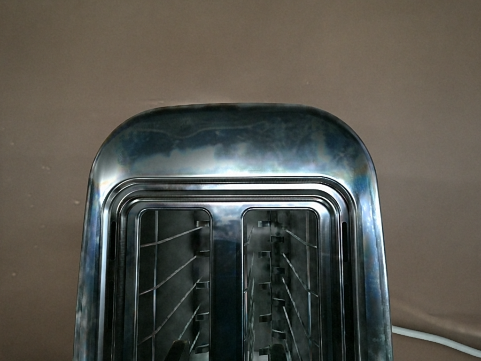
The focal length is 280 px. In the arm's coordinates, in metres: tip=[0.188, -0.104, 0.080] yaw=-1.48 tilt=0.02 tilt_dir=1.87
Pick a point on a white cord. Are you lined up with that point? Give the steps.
White cord: at (410, 331)
Where the gripper would land: (243, 284)
Error right in the picture ~ 0.173 m
Error up in the picture ~ -0.054 m
Picture right, in the arm's axes = (cos(yaw), sin(yaw)) = (cos(-1.48), sin(-1.48)) = (0.091, -0.996)
Picture up, in the arm's axes = (-sin(yaw), cos(yaw)) = (0.996, 0.091)
Move = error right * picture right + error up * picture up = 0.173 * (0.091, -0.996) + (-0.054) * (0.996, 0.091) = (-0.038, -0.177) m
Goal = tip + move = (0.188, -0.104) + (-0.038, -0.177) = (0.150, -0.281) m
Distance to move = sqrt((-0.038)**2 + (-0.177)**2) = 0.181 m
Lined up (within 0.02 m)? 0.181 >= 0.02, so no
